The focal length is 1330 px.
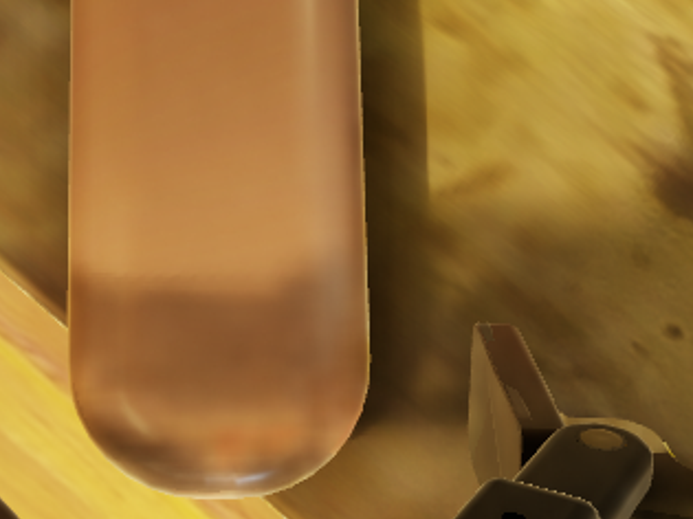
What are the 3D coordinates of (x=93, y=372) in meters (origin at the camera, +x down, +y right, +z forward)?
(0.018, -0.040, 0.209)

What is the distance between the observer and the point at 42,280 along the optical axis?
0.237 m

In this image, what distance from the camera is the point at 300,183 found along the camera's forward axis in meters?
0.214

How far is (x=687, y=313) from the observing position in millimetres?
247

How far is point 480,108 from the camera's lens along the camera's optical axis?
248 mm

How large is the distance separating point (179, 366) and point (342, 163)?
42mm

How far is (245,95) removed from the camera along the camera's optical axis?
0.215 metres

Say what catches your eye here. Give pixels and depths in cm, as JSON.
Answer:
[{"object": "glasses case", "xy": [225, 53], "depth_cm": 21.6}]

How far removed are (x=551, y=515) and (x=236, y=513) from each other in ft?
2.864

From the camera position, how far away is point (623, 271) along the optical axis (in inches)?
9.71

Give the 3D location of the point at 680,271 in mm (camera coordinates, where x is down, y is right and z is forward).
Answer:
(2, 60, 248)

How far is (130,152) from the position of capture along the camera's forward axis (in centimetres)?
21.2

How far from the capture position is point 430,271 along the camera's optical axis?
0.799ft
